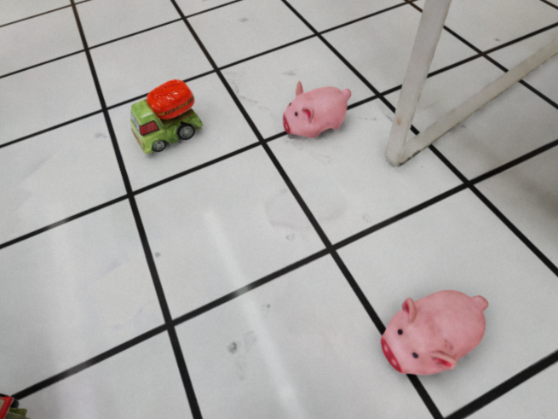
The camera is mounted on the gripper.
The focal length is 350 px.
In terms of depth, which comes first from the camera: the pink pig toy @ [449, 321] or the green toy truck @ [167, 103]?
The pink pig toy.
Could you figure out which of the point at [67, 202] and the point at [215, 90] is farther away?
The point at [215, 90].
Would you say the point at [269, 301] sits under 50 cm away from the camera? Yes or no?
Yes.
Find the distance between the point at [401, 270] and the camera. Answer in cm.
19.6 cm.
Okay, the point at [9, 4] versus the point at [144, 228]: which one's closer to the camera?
The point at [144, 228].
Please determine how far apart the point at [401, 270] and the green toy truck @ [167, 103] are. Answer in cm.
18.3 cm.
